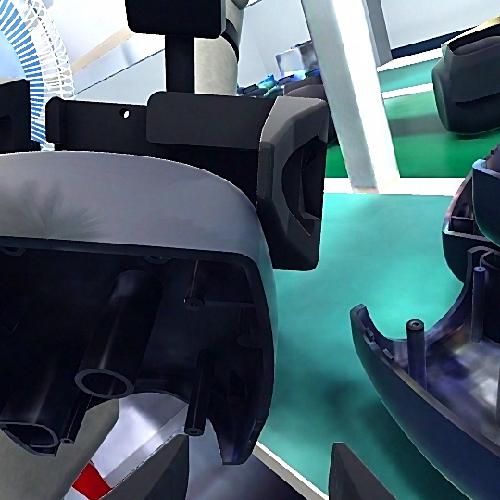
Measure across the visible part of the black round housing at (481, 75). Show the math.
Real span ≈ 12.0 cm
Opposite edges: (468, 34), (499, 127)
Apparent span = √((499 − 468)² + (127 − 34)²) = 98 px
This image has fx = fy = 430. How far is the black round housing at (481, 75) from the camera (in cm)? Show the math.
Depth = focal length × real span ÷ apparent span = 430 × 12.0 ÷ 98 = 52.7 cm
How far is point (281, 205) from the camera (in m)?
0.118
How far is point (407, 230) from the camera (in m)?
0.394
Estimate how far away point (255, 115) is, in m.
0.172
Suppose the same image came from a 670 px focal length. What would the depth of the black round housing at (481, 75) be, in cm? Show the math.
Depth = focal length × real span ÷ apparent span = 670 × 12.0 ÷ 98 = 82.0 cm
